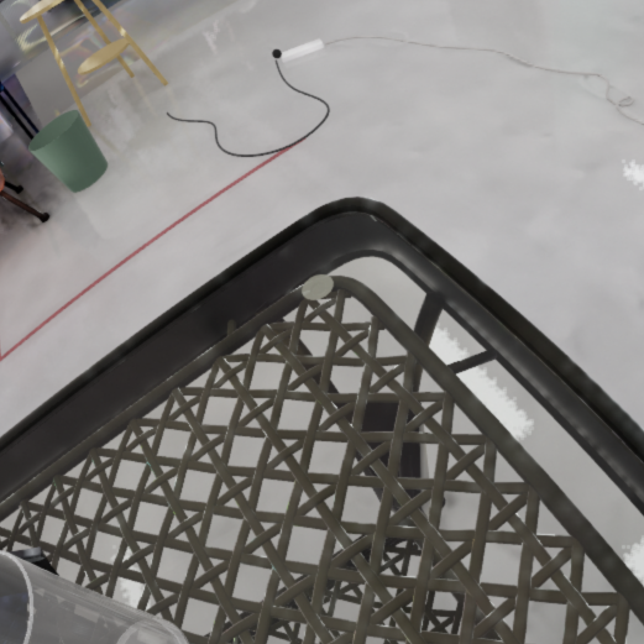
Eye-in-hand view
* **pixel [210, 286] camera distance:** 46.0 cm
* **pixel [250, 261] observed depth:** 46.4 cm
* **pixel [587, 401] range from camera:** 30.0 cm
* **depth to pixel [215, 278]:** 46.2 cm
* **3D dist pixel [250, 261] to pixel [210, 286]:** 3.9 cm
